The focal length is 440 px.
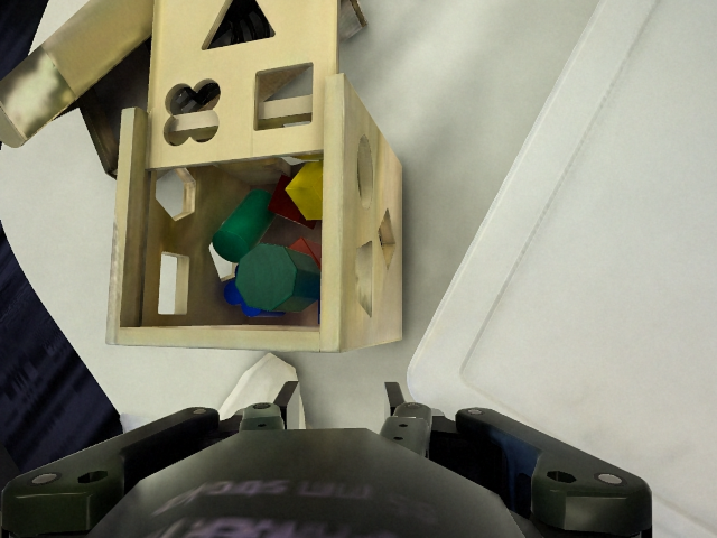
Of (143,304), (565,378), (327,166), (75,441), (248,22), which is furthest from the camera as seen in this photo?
(75,441)

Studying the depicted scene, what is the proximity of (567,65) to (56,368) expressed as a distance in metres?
1.659

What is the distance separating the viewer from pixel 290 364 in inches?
14.41

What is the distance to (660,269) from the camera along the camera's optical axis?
0.624ft

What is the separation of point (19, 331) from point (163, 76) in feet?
5.286

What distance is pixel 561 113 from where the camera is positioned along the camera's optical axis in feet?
0.681

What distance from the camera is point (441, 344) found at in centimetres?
21.2

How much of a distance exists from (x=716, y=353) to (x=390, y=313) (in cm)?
17.5

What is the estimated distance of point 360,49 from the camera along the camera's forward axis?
0.378 m

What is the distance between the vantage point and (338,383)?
352mm

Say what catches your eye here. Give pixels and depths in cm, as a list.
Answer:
- green block (291, 283): 24.9 cm

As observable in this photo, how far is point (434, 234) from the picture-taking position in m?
0.342

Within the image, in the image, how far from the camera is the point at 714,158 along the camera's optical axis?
189 mm

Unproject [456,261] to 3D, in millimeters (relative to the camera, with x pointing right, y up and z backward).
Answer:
(74, 5, -335)

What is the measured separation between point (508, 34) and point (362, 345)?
0.269 m

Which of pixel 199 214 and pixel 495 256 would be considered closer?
pixel 495 256

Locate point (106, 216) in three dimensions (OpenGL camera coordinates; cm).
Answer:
(-25.1, 5.2, -44.2)

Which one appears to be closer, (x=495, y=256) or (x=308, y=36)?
(x=495, y=256)
